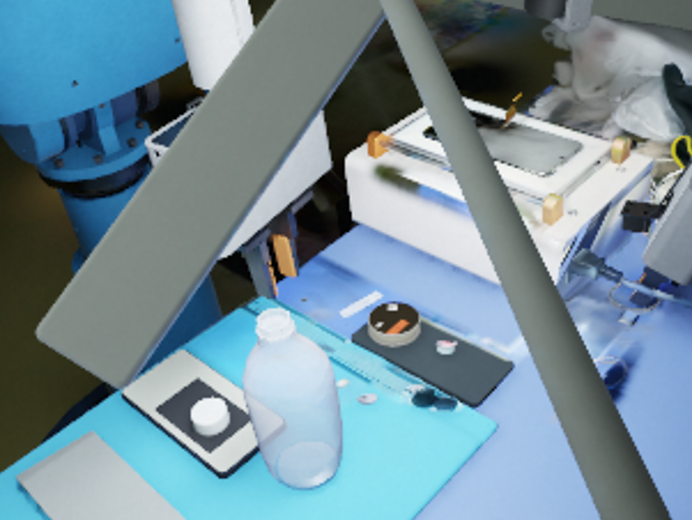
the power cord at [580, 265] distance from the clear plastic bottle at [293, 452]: 0.32 m
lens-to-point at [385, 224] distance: 0.89 m
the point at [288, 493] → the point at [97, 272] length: 0.37 m
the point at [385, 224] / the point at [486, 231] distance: 0.68 m
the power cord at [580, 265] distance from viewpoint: 0.75 m
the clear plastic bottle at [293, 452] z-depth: 0.62 m
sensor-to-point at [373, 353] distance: 0.76 m
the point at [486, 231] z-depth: 0.21 m
